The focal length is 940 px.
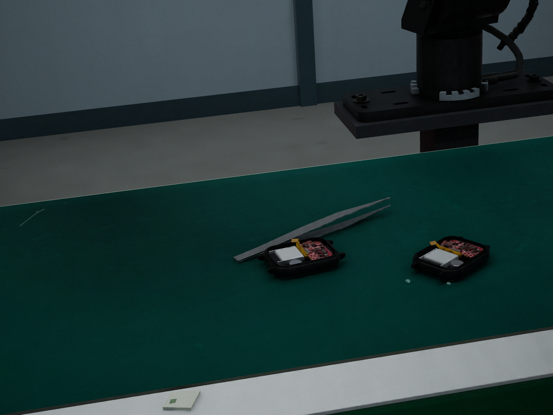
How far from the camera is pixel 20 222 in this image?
0.74 metres

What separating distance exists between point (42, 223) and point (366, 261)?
263 mm

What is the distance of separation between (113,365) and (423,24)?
46.4 centimetres

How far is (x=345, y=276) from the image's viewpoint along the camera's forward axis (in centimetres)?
62.2

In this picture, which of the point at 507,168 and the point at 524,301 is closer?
the point at 524,301

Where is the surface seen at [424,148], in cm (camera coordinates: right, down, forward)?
(14.8, -6.0, 94.2)

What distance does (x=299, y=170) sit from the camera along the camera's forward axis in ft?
2.64

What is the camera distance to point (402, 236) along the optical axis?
0.67 m

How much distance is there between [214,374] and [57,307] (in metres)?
0.14

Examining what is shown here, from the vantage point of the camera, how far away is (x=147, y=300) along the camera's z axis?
0.61 meters

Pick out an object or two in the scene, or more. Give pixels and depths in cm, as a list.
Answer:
- silver fine tipped tweezers (297, 233): 67.0 cm
- off-white square (186, 400): 50.2 cm

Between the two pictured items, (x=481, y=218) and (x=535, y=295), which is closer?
(x=535, y=295)

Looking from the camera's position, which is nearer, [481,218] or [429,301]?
[429,301]

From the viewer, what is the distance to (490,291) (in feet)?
1.94

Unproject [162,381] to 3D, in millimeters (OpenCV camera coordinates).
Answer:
(-63, 97, 520)

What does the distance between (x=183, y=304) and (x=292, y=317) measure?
0.07 metres

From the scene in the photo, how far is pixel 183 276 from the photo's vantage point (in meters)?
0.64

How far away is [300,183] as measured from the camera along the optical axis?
0.78 m
